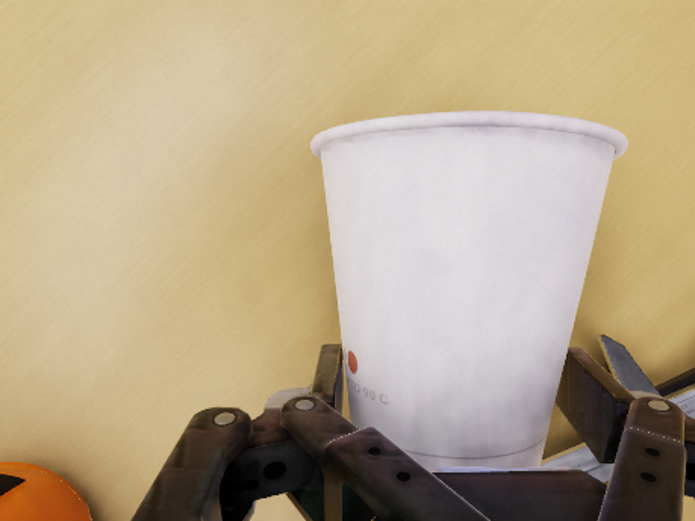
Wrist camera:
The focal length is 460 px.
<question>Where is the spot at pixel <106, 389> left-right relative to the gripper fingers, and how far? Answer in cm.</question>
<answer>left by 13.1</answer>
<question>In which lateral direction, left or right, does the spot at pixel <197, 177> sit relative to the gripper?</question>
<answer>left</answer>
<question>What forward distance along the tool axis separates the fingertips from the spot at pixel <686, 329>? Answer in cm.</question>
<answer>1.6</answer>
<question>Please say if the spot at pixel <686, 329> is on the left or right of the tool.</question>
<answer>right</answer>
<question>Tell me the along-axis distance from the gripper's tips to the spot at pixel <106, 389>. Answer in cm.</question>
<answer>0.7</answer>
